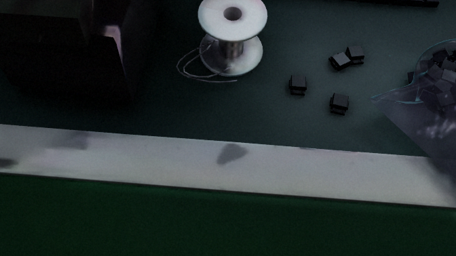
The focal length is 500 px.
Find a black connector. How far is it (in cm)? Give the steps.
Position in the image: (338, 103)
Edge pixels: (336, 114), (341, 94)
Apparent size = sqrt((341 - 336)^2 + (114 - 94)^2) = 21 px
Actual size ≈ 2.1 cm
Depth = focal length * actual size / apparent size = 500 * 2.1 / 21 = 50.0 cm
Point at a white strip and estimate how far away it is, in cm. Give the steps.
Position in the image: (322, 169)
Edge pixels: (228, 192), (232, 141)
Apparent size = sqrt((232 - 228)^2 + (192 - 141)^2) = 51 px
Actual size ≈ 5.0 cm
Depth = focal length * actual size / apparent size = 500 * 5.0 / 51 = 49.0 cm
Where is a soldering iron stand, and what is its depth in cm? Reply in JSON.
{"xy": [28, 5], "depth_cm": 38.4}
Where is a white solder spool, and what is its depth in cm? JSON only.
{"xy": [224, 37], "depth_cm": 47.8}
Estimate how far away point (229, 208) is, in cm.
44.3
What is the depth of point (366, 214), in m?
0.44
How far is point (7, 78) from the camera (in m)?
0.50
